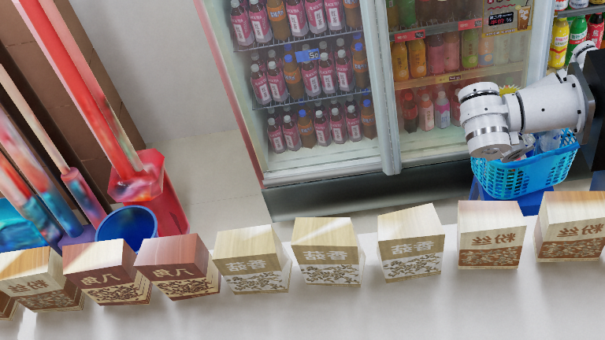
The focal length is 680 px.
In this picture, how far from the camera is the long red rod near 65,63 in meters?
Approx. 2.50 metres.
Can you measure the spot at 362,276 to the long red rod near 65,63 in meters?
Approx. 1.58 metres.
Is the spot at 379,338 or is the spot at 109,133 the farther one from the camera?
The spot at 109,133.
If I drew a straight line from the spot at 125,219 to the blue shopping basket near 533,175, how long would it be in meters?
Approx. 1.78 metres.
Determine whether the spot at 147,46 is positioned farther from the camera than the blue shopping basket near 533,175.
Yes.
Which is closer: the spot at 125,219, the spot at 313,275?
The spot at 313,275.
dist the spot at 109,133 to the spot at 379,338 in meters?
Approx. 1.78 metres.
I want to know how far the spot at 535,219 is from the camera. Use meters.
Approx. 1.45 metres.
